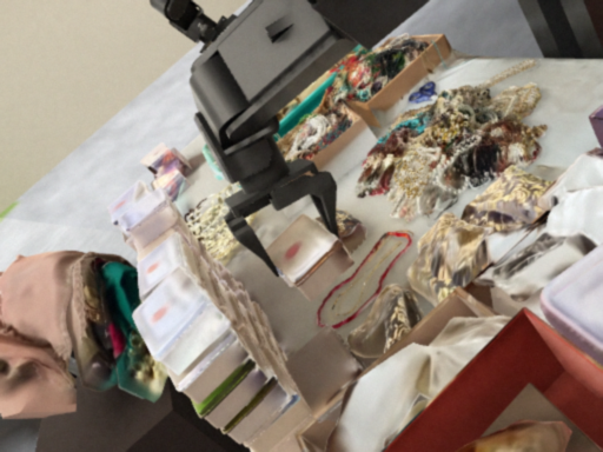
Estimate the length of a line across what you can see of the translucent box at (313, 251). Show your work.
True span ≈ 6.8 cm
Endpoints: (286, 277), (332, 234)
Span in the image = √((332 − 286)² + (277 − 234)²) = 63 px
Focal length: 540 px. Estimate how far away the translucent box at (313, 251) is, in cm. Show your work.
Depth = focal length × true span ÷ span in the image = 540 × 6.8 ÷ 63 = 58.3 cm
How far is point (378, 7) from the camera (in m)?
0.412
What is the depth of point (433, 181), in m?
0.794
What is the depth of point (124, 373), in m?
1.161
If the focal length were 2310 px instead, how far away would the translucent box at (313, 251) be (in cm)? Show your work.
Depth = focal length × true span ÷ span in the image = 2310 × 6.8 ÷ 63 = 249.3 cm
